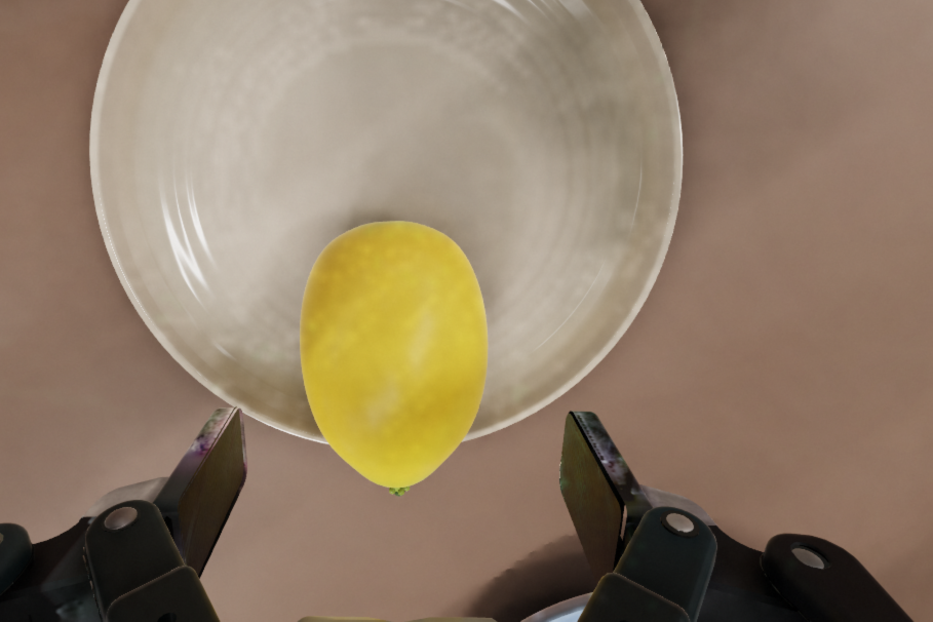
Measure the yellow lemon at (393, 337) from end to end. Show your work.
Real span ≈ 8.9 cm
Edge pixels: (393, 220), (393, 493)
Span in pixels = 493 − 220 = 273 px
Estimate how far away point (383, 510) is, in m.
0.24
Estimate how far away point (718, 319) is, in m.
0.22
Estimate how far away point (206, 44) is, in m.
0.18
